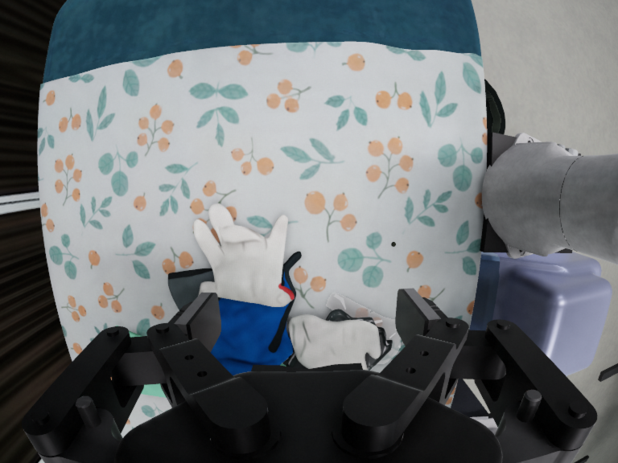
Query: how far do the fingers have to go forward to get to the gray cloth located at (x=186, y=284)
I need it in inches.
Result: 9.6 in
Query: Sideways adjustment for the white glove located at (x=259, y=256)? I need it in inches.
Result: Left by 2.4 in
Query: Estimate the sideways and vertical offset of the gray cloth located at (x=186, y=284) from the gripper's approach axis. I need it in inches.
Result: Left by 6.6 in, down by 3.2 in
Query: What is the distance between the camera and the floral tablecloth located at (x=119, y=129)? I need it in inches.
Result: 14.4 in
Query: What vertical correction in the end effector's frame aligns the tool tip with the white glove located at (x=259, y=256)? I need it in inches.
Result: Down by 1.5 in
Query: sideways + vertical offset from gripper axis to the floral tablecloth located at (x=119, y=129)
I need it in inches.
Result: Left by 10.5 in, up by 5.5 in
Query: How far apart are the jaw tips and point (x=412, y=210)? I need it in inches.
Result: 11.3 in
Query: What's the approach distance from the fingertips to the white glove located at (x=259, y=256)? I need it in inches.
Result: 9.5 in
